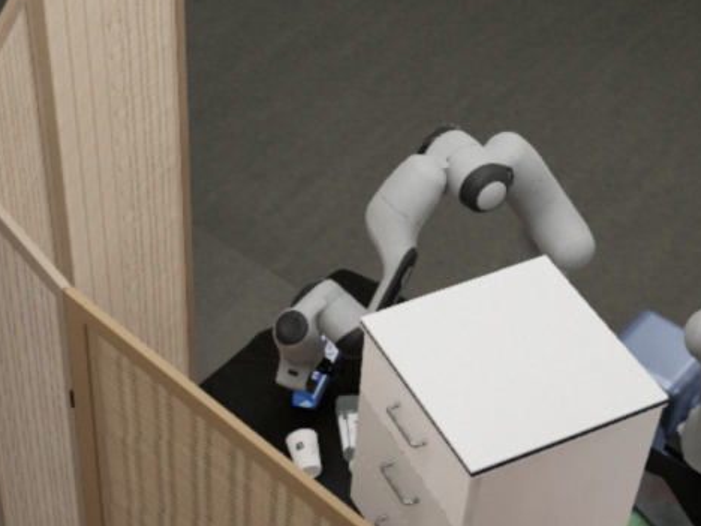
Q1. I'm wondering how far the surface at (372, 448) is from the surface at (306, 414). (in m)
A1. I'd say 0.43 meters.

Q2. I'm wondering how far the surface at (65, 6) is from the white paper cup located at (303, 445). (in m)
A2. I'd say 1.01 meters.

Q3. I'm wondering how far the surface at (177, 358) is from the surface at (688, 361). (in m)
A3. I'd say 1.36 meters.

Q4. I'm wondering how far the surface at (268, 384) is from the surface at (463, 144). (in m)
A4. I'd say 0.73 meters.

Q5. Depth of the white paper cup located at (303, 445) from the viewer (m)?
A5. Maybe 3.29 meters.

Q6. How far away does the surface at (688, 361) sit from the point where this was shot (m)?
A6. Around 3.56 meters.

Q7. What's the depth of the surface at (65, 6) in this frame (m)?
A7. Maybe 3.02 meters.

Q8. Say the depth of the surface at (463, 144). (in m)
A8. Its depth is about 3.13 meters.

